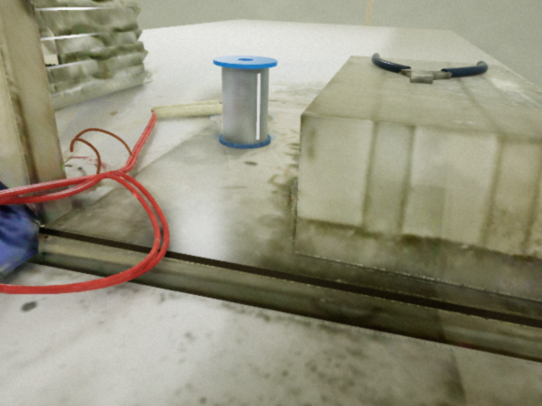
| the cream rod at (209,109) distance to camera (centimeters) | 56 |
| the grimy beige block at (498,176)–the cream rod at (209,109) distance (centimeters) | 40 |
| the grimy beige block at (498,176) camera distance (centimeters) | 23 |
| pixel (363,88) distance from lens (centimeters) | 33 |
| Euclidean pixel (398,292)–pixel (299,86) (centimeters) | 58 |
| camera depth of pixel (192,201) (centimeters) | 33 |
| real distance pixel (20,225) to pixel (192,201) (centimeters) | 12 |
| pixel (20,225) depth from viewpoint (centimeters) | 25 |
